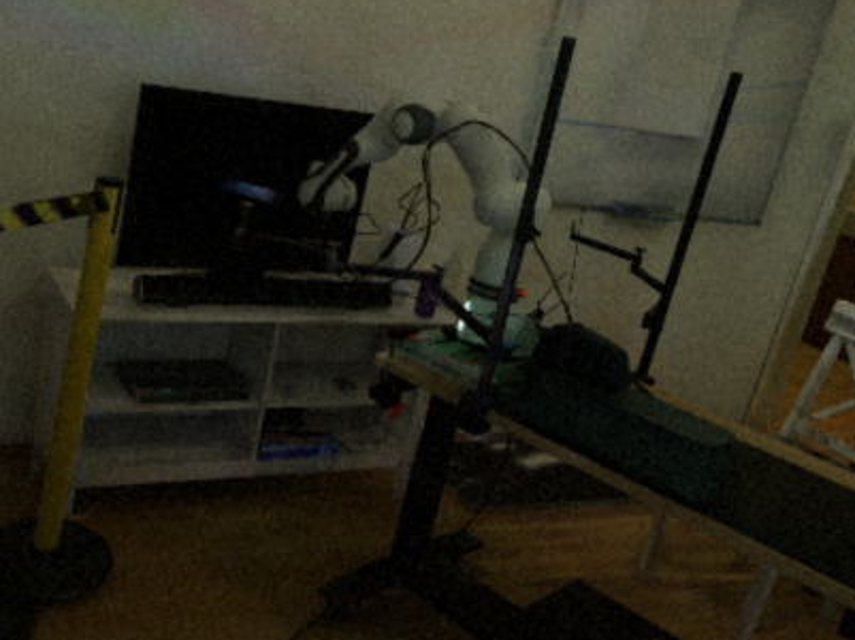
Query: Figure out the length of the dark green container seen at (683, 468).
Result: 1.4 ft
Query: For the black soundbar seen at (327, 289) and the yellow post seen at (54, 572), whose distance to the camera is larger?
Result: the black soundbar
